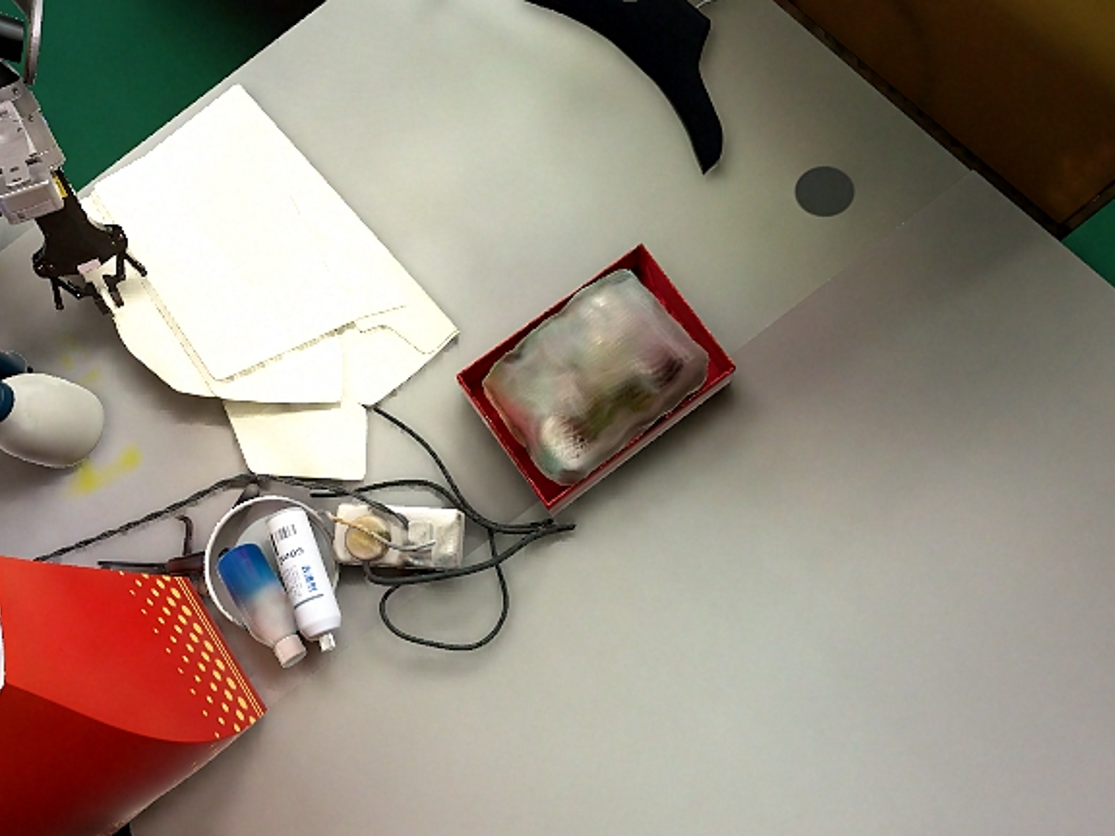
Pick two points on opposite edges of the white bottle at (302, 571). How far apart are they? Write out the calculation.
Physical size ≈ 13.5 cm
Endpoints: (282, 510), (329, 650)
Size in the image = sqrt((329 - 282)^2 + (650 - 510)^2) = 148 px
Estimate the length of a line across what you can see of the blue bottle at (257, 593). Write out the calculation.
Physical size ≈ 9.7 cm
Endpoints: (232, 547), (282, 639)
Size in the image = sqrt((282 - 232)^2 + (639 - 547)^2) = 105 px
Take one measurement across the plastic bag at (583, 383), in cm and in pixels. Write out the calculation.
Physical size ≈ 17.4 cm
Endpoints: (515, 437), (670, 315)
Size in the image = sqrt((670 - 515)^2 + (437 - 315)^2) = 197 px
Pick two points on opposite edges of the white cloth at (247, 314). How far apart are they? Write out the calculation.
Physical size ≈ 26.1 cm
Endpoints: (170, 384), (358, 216)
Size in the image = sqrt((358 - 170)^2 + (384 - 216)^2) = 252 px
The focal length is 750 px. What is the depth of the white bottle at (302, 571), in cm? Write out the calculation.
Depth = focal length * physical size / size in the image = 750 * 13.5 / 148 = 68.4 cm
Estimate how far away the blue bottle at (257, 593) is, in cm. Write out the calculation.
Depth = focal length * physical size / size in the image = 750 * 9.7 / 105 = 69.3 cm
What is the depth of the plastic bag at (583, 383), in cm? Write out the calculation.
Depth = focal length * physical size / size in the image = 750 * 17.4 / 197 = 66.2 cm
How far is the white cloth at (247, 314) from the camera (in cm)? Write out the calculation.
Depth = focal length * physical size / size in the image = 750 * 26.1 / 252 = 77.7 cm
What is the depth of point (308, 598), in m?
0.668
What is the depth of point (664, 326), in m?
0.651
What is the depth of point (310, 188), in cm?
81.4
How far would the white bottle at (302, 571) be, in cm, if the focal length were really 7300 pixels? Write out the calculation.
Depth = focal length * physical size / size in the image = 7300 * 13.5 / 148 = 665.9 cm
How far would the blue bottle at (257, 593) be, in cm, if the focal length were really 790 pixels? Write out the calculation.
Depth = focal length * physical size / size in the image = 790 * 9.7 / 105 = 73.0 cm
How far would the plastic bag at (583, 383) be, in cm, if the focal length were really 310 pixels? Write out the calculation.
Depth = focal length * physical size / size in the image = 310 * 17.4 / 197 = 27.4 cm
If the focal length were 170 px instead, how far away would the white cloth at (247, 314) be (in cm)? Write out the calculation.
Depth = focal length * physical size / size in the image = 170 * 26.1 / 252 = 17.6 cm
